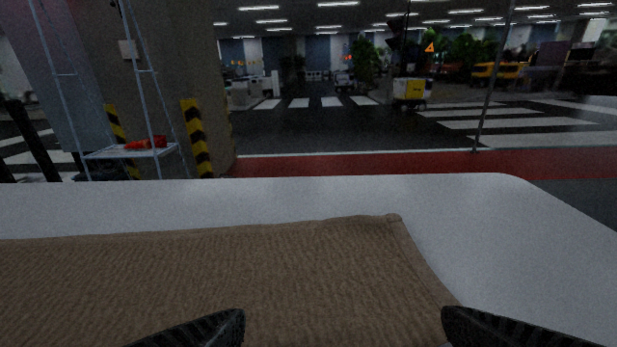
Where along the depth axis is the rack located at (158, 151), counting from the camera? Round it.

173 centimeters.

Is the spot at (341, 232) in front of the spot at (158, 295), as seen from the camera? (Y/N)

N.

Please estimate how far the rack located at (158, 151) lies from the spot at (361, 287). Round it.

191 centimeters.

Which one is closer to the lens, the spot at (265, 319) or the spot at (107, 225), in this image?

The spot at (265, 319).

How much farther into the scene does the spot at (460, 282) lie than the spot at (431, 325)? Round it.

5 centimeters.

Distance of the spot at (361, 287) from the lens? Round it.

22 centimeters.

Quick check: how far is the spot at (265, 319) from the spot at (341, 232)? Round it.

13 centimeters.

